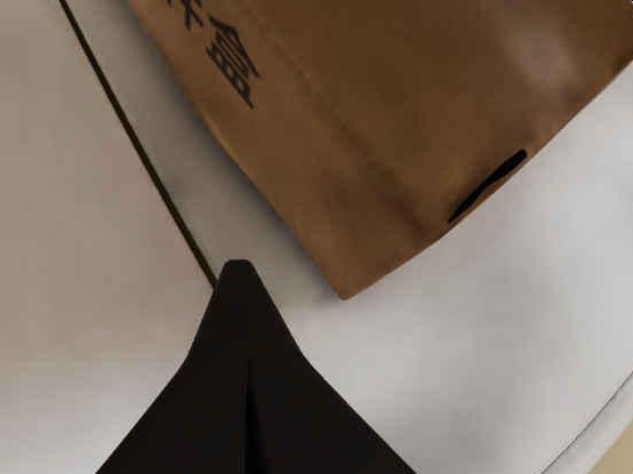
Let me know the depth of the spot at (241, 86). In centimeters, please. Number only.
13
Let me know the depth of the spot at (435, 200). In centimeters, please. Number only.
10
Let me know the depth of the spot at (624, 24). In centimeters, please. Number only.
13
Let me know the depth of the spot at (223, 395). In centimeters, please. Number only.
6
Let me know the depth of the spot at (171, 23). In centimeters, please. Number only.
14
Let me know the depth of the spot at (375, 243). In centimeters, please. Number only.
12
